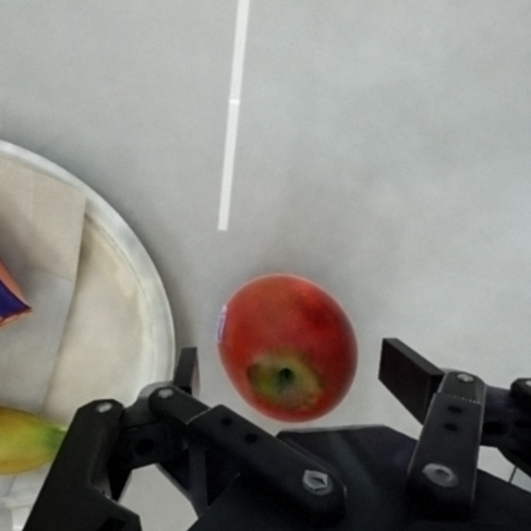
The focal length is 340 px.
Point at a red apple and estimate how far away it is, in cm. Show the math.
Location: (297, 342)
Edge pixels: (233, 293), (342, 402)
Size in pixels = √((342 - 233)² + (402 - 293)²) = 154 px
Physical size ≈ 7.2 cm
Depth = focal length · physical size / size in pixels = 340 · 7.2 / 154 = 15.9 cm
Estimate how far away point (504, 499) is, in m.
0.074
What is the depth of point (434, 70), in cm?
18.4
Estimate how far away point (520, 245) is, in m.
0.214
